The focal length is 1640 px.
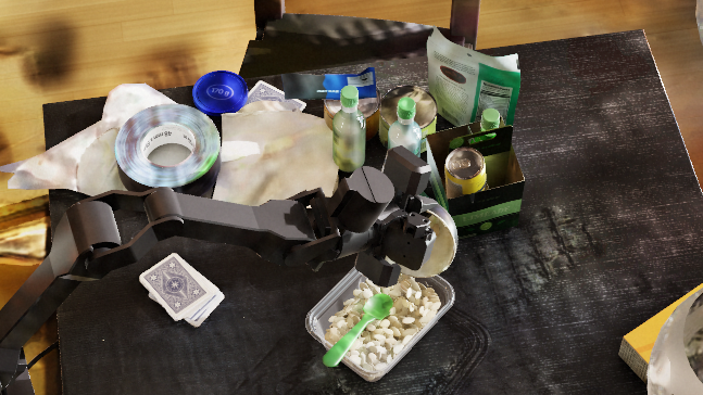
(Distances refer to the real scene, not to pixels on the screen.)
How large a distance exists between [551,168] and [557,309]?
0.243 meters

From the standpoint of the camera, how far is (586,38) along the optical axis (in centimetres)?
258.4

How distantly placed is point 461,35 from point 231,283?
841mm

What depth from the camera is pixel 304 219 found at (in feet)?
6.548

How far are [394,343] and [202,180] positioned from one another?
385 millimetres

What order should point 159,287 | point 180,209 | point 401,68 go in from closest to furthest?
point 180,209 → point 159,287 → point 401,68

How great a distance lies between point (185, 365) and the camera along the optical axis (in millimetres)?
2247

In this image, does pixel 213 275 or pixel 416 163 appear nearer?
pixel 416 163

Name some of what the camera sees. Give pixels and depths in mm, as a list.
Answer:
- playing card (178, 292): 2298 mm
- big tape roll (203, 173): 2371 mm
- clear lunch box (321, 317): 2234 mm
- blue lid (227, 87): 2513 mm

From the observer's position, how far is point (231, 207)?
1942 millimetres

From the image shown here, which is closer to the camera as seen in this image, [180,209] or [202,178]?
[180,209]

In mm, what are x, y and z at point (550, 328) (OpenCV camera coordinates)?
(276, 182, 2284)

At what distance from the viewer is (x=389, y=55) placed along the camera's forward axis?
293.2 cm

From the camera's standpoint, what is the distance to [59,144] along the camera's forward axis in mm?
2427

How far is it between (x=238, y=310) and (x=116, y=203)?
1.412ft

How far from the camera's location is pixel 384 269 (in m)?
2.122

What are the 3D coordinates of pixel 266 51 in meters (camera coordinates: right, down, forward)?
(-0.152, -0.262, 2.940)

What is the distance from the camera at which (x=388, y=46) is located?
2.945 metres
